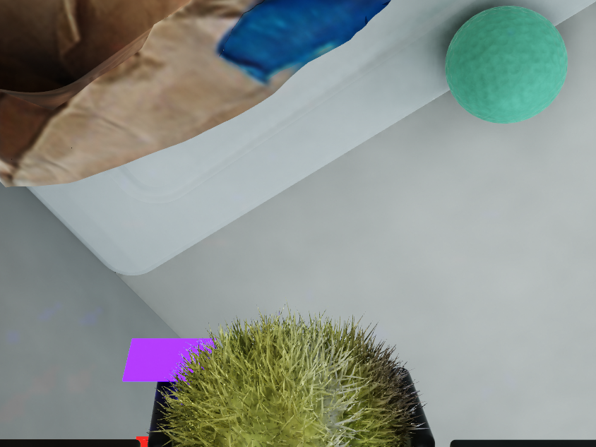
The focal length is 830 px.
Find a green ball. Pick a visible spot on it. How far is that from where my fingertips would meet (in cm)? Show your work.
Where the fingertips would meet: at (283, 405), depth ≈ 17.5 cm
Green ball: at (496, 45), depth ≈ 29.0 cm
Forward = object depth - fingertip depth = 29.0 - 17.5 = 11.5 cm
Right of the fingertips ≈ 8.1 cm
Down from the fingertips ≈ -9.4 cm
Distance = √(forward² + right² + down²) = √(11.5² + 8.1² + (-9.4)²) = 16.9 cm
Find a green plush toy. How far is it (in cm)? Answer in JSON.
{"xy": [272, 392], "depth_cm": 14.4}
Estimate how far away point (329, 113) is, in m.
0.340
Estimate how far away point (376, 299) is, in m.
0.396
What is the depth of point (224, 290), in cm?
39.2
